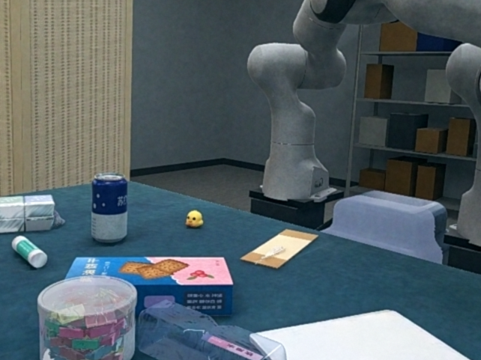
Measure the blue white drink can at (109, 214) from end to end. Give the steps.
Real size ≈ 12.9 cm
Edge pixels: (109, 172), (109, 242)
Size in pixels = 242 - 172 = 70 px
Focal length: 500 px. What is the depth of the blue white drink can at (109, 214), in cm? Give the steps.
Distance = focal length * real size / size in pixels = 500 * 12.9 / 70 = 92.1 cm
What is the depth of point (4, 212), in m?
0.925
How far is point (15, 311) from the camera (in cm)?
62.6
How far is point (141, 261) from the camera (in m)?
0.694
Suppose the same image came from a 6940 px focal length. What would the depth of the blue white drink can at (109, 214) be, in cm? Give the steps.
Distance = focal length * real size / size in pixels = 6940 * 12.9 / 70 = 1278.9 cm
